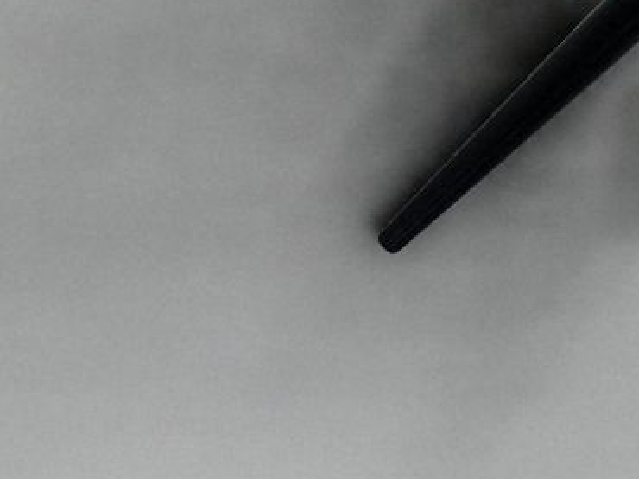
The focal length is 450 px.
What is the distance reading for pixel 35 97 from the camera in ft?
0.32

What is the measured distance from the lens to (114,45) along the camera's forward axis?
9.8cm

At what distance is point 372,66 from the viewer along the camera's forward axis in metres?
0.12

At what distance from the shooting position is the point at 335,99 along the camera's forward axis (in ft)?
0.38

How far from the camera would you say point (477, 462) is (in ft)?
0.49

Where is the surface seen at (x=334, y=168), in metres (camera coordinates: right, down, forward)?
(0.002, -0.020, 0.120)

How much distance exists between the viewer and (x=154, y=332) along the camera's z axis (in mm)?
118

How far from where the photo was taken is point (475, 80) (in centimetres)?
12.4

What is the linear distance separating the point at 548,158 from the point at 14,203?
0.14 m

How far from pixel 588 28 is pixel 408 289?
0.08m

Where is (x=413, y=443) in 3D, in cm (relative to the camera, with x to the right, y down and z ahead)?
(2.3, 5.4, 14.4)

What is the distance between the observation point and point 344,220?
0.12 m

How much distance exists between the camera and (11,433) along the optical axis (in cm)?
11.4

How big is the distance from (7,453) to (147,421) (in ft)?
0.12

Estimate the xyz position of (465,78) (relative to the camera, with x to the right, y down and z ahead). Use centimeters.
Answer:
(3.7, -4.4, 12.3)
